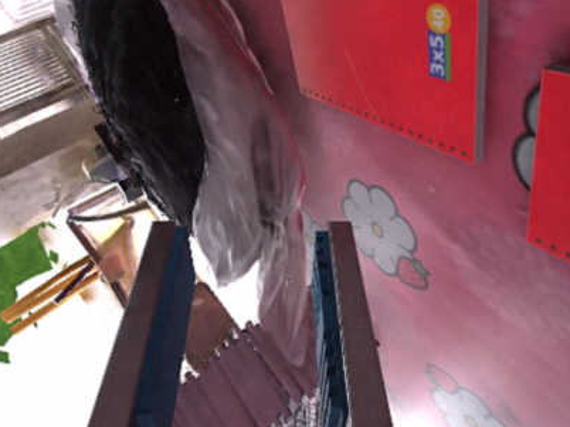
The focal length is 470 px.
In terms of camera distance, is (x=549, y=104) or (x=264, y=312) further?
(x=264, y=312)

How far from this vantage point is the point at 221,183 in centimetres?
33.5

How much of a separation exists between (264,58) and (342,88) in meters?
0.09

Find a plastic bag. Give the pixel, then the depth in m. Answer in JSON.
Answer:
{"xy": [243, 234], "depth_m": 0.354}

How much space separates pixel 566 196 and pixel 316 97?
0.15m

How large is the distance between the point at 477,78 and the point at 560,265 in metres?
0.09

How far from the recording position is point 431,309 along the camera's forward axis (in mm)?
319

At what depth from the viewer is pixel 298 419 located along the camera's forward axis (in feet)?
1.42

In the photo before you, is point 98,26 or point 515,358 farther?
point 98,26

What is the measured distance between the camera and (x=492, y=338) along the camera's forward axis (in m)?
0.28

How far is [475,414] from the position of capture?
34.7 cm

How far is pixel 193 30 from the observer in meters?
0.29

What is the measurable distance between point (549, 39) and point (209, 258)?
12.06 inches

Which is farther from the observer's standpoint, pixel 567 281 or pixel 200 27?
pixel 200 27

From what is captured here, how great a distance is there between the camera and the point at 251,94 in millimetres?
307

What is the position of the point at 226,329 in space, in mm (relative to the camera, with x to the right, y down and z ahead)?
(-197, 376, 1581)

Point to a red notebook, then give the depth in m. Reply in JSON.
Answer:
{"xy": [383, 19], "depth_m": 0.203}

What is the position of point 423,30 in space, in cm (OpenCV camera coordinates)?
(5.6, -7.5, 18.9)

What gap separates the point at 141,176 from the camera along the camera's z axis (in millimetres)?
422
